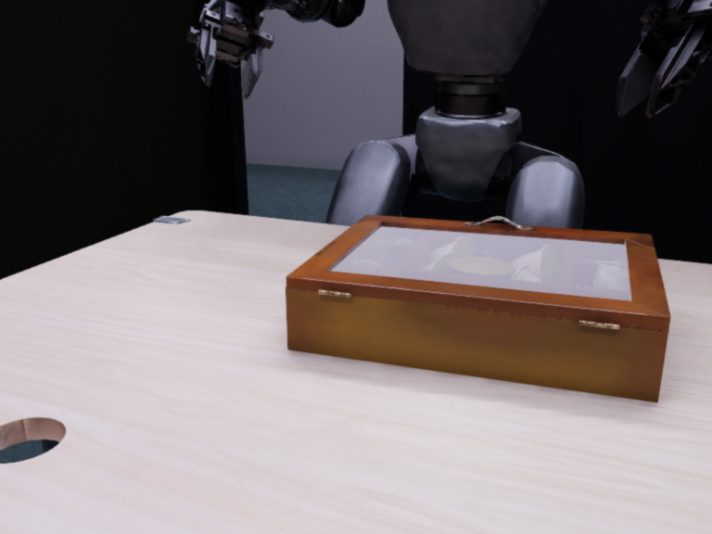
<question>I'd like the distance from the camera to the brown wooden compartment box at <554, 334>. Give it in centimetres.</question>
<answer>45.3 centimetres</answer>
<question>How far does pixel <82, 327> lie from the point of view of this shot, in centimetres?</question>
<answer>56.7 centimetres</answer>
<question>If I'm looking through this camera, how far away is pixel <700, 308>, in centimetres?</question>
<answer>60.0 centimetres</answer>
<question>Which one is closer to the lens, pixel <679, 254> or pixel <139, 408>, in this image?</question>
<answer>pixel <139, 408></answer>
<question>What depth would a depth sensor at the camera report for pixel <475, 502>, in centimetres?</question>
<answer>35.4 centimetres</answer>
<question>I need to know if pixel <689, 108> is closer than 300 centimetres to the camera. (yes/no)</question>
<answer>yes</answer>
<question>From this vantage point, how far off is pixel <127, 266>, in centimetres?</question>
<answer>71.6 centimetres</answer>
